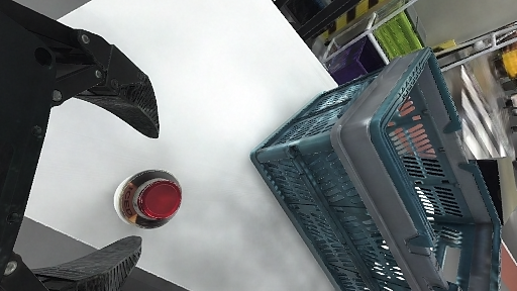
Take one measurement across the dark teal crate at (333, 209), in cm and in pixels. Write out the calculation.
Real span ~ 38.9 cm
Opposite edges: (297, 233), (476, 162)
Span in the image = sqrt((476 - 297)**2 + (233 - 162)**2) = 193 px
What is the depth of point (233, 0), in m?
0.482
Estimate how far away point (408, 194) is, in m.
0.257
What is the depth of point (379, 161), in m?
0.257
